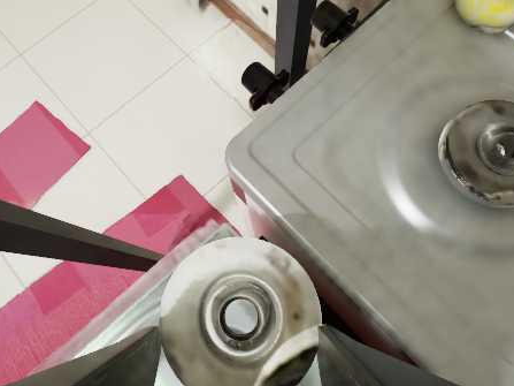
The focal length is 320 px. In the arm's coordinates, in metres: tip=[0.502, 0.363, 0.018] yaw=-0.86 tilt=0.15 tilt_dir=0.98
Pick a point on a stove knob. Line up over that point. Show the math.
Stove knob: at (330, 14)
Spot straight below the gripper: (248, 336)
Gap right in the picture ≈ 0.067 m
Gap up in the picture ≈ 0.256 m
Picture right, in the arm's axes = (cos(yaw), sin(yaw)) = (cos(-0.86), sin(-0.86)) = (0.652, -0.758)
Picture up, in the arm's axes = (-sin(yaw), cos(yaw)) = (0.758, 0.652)
Move = gap right × picture right + gap up × picture up = 0.067 × (0.652, -0.758) + 0.256 × (0.758, 0.652) = (0.238, 0.116) m
Goal = tip + move = (0.502, 0.363) + (0.238, 0.116) = (0.740, 0.479) m
Length of the move = √(0.238² + 0.116²) = 0.265 m
Lined up before the move (within 0.02 m)? 0.265 ≥ 0.02, so no
